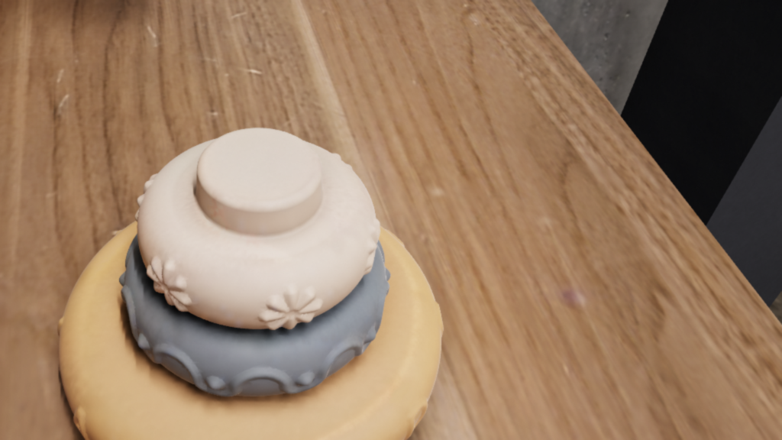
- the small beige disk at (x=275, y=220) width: 5.0 cm
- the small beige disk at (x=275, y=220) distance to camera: 15.3 cm
